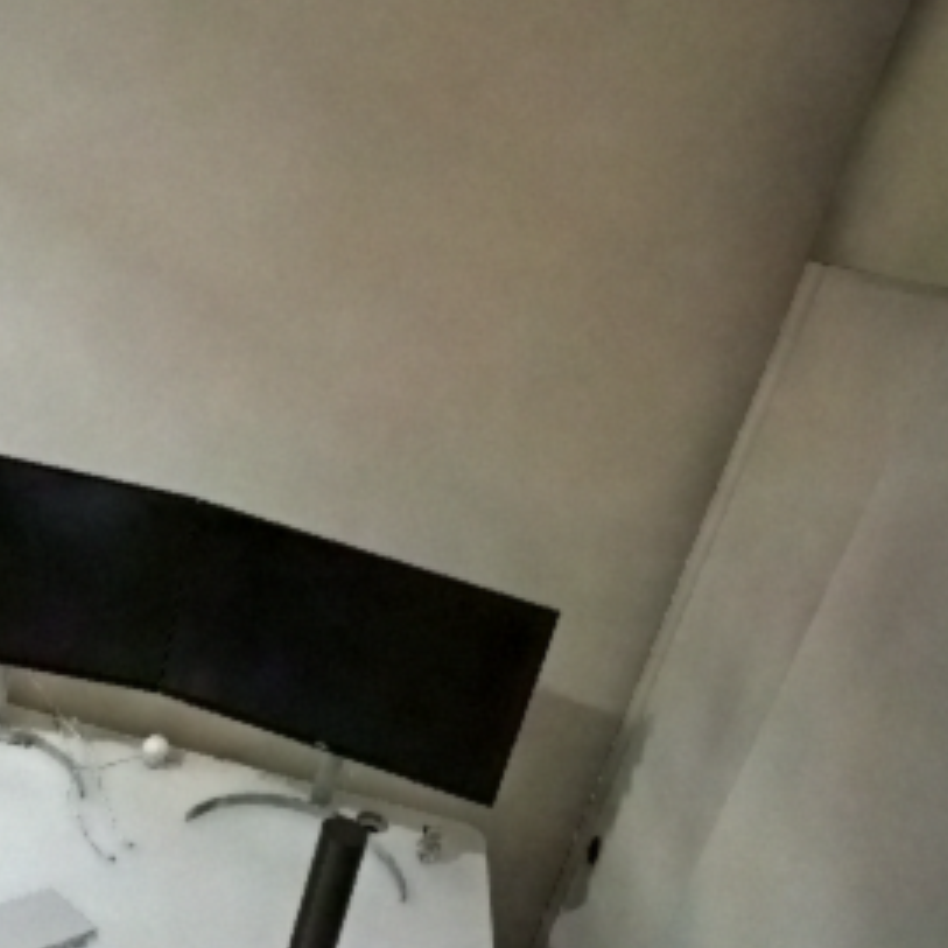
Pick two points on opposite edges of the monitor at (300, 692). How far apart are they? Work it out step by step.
Physical size: about 60.8 cm
Endpoints: (168, 651), (510, 758)
Size in the image = sqrt((510 - 168)^2 + (758 - 651)^2) = 358 px
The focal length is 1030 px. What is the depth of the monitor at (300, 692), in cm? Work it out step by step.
Distance from the camera = focal length * physical size / size in the image = 1030 * 60.8 / 358 = 174.9 cm
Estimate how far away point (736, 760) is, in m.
1.470
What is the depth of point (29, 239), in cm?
171.3
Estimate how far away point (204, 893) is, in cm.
166.5
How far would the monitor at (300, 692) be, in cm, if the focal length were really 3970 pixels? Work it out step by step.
Distance from the camera = focal length * physical size / size in the image = 3970 * 60.8 / 358 = 674.2 cm
